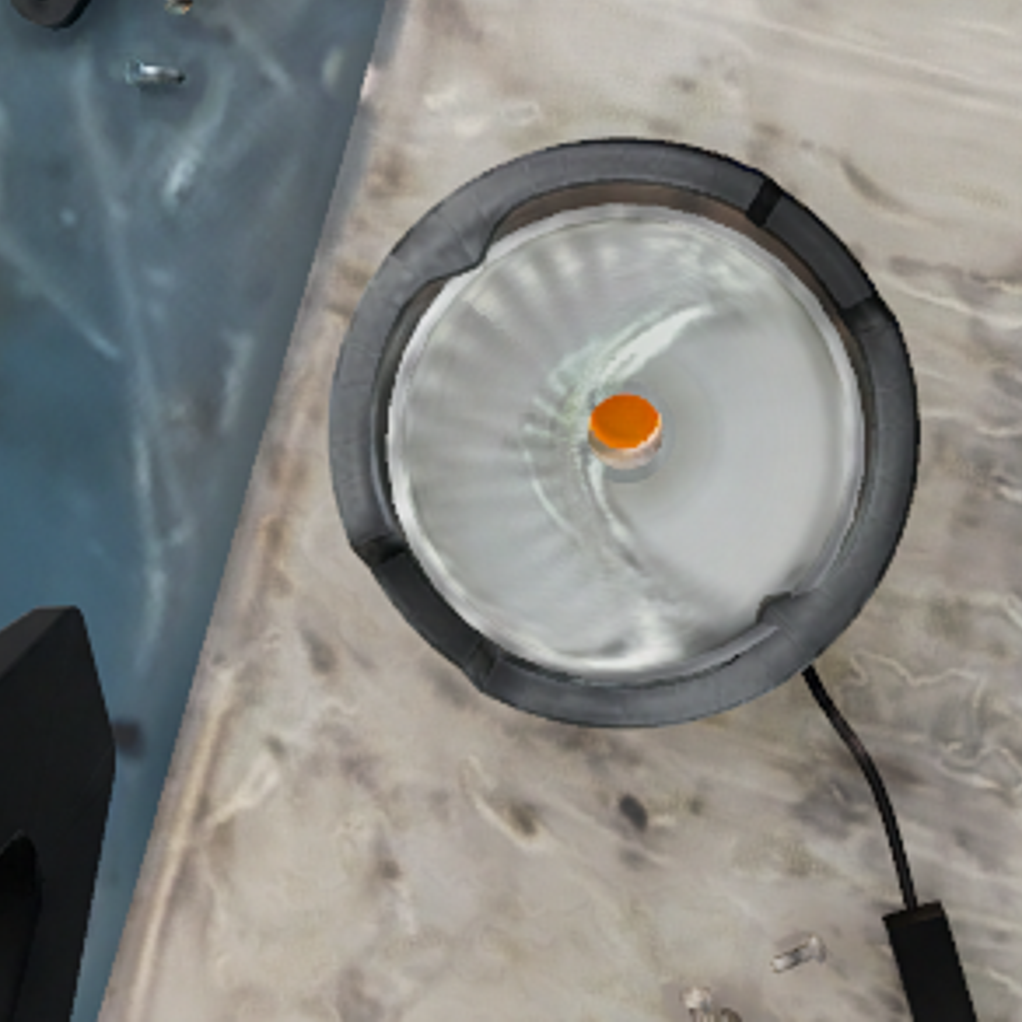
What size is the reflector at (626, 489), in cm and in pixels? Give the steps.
Actual span ≈ 4.9 cm
Edge pixels: (626, 207), (626, 682)
Span in the image = 682 - 207 = 475 px
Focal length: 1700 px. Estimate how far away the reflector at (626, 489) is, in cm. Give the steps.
Distance = focal length · actual span / span in the image = 1700 · 4.9 / 475 = 17.5 cm
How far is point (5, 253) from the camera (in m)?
0.24
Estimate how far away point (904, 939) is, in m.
0.22
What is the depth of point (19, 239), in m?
0.24
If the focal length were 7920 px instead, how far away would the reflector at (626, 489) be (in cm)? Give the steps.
Distance = focal length · actual span / span in the image = 7920 · 4.9 / 475 = 81.7 cm
